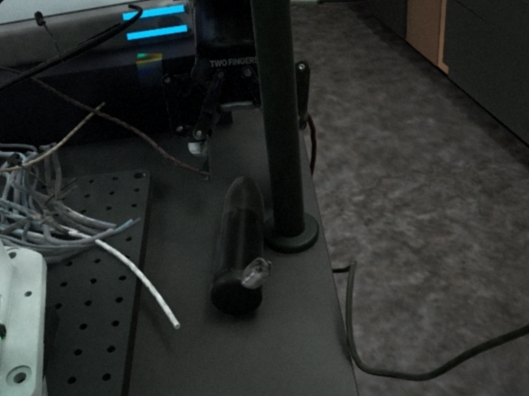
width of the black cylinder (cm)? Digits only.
3.8

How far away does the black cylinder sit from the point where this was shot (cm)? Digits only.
47.6

